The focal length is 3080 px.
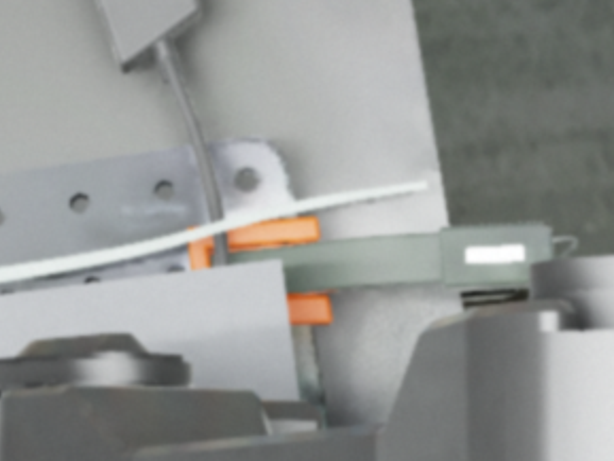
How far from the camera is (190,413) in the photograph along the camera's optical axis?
68.1 cm

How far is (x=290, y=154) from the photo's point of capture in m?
0.938

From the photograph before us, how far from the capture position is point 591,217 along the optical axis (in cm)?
172.1

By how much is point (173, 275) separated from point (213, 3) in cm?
12.6

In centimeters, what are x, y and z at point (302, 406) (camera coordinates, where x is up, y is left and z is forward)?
(-4.0, 0.1, 69.9)

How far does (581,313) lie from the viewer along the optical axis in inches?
18.26

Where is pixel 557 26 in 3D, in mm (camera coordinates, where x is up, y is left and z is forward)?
(115, -141, 1732)

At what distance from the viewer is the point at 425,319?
934mm

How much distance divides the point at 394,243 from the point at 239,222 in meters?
0.046

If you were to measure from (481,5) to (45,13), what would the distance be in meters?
0.814

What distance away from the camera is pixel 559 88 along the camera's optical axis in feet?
5.670

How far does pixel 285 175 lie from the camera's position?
924mm

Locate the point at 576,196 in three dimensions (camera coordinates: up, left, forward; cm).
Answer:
(1.9, -15.1, 172.2)

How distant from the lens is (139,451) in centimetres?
65.4

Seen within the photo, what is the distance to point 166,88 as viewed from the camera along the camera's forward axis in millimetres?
938
